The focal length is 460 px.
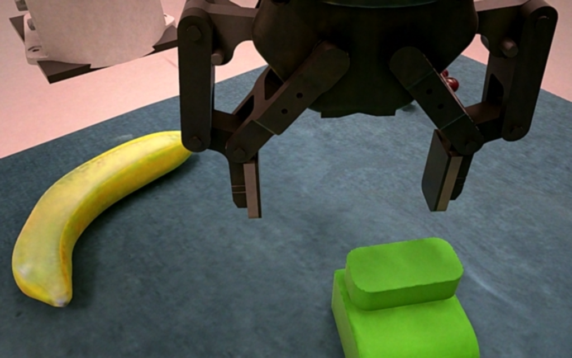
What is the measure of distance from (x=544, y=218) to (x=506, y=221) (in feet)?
0.097

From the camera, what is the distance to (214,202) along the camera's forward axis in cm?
35.9

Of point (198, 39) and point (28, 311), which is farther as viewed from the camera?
point (28, 311)

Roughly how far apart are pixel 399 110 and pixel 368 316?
266 mm

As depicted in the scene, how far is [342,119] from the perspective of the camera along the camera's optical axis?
444mm

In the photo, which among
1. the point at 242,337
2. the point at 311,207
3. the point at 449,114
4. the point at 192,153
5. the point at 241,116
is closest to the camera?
the point at 449,114

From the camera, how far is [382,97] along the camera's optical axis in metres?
0.184

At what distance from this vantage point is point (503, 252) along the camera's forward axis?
318 mm

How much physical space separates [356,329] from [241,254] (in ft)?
0.367

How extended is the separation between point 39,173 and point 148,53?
22.6 centimetres

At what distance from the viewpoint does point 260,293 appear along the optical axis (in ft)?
0.970

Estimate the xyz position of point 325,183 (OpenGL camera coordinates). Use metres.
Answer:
(0.032, -0.004, -0.374)

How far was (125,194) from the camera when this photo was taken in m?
0.353

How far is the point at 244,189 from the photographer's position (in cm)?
21.8

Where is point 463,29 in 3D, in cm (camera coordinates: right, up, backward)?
(6.4, 5.4, -16.7)

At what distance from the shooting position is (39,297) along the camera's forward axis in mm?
274

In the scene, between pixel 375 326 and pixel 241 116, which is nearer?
pixel 241 116
